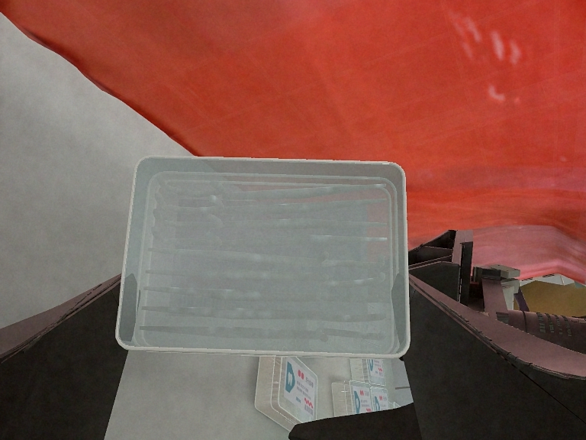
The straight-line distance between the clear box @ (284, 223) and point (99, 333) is 56mm.
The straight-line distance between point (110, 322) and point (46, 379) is 32mm.
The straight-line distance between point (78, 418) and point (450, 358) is 84mm.
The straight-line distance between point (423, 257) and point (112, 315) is 192mm.
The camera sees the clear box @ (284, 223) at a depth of 138mm.
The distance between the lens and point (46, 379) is 96mm.
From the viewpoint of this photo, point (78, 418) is 110mm away.
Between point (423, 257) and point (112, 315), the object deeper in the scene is point (423, 257).
